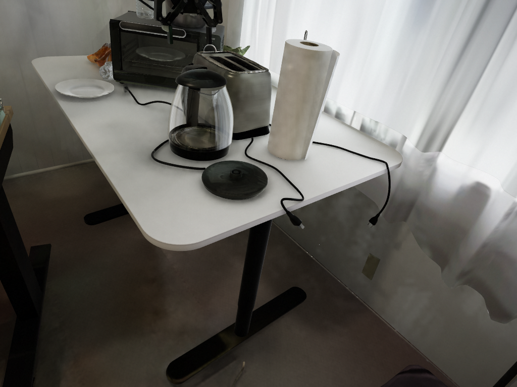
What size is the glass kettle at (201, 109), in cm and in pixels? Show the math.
True size ~ 21.5 cm
Edge pixels: (197, 160), (206, 67)
Size in the image = sqrt((206 - 197)**2 + (160 - 67)**2) = 93 px
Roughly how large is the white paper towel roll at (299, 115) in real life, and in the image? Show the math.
True size ~ 28.9 cm
Edge pixels: (292, 160), (313, 41)
Size in the image = sqrt((313 - 292)**2 + (160 - 41)**2) = 121 px
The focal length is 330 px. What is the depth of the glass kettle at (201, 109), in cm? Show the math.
Distance from the camera = focal length * true size / size in the image = 330 * 21.5 / 93 = 76.3 cm
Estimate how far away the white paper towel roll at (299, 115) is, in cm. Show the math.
Distance from the camera = focal length * true size / size in the image = 330 * 28.9 / 121 = 78.8 cm
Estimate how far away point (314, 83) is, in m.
0.77
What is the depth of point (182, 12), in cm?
72.2
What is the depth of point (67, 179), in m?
1.89
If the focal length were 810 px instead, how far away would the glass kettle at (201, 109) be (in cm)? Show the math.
Distance from the camera = focal length * true size / size in the image = 810 * 21.5 / 93 = 187.3 cm
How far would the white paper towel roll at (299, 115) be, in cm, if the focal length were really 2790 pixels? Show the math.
Distance from the camera = focal length * true size / size in the image = 2790 * 28.9 / 121 = 666.4 cm
